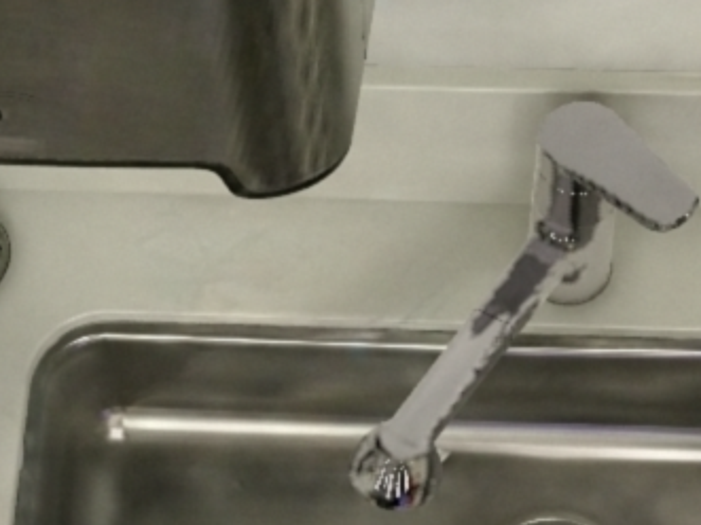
The distance from the camera to the surface at column 111, row 1 is 4 ft.
The distance from the surface at column 111, row 1 to the surface at column 632, row 244 is 2 ft.
In this image, the depth of the surface at column 24, row 392 is roughly 5 ft.
The range from the camera to the surface at column 335, row 464 is 6 ft.
Seen from the camera, the surface at column 634, row 263 lies at a depth of 6 ft.
The z-distance from the camera to the surface at column 456, row 41 is 5 ft.
From the viewpoint of this photo, the surface at column 632, row 244 is 6 ft away.
In camera coordinates, the surface at column 502, row 15 has a depth of 5 ft.
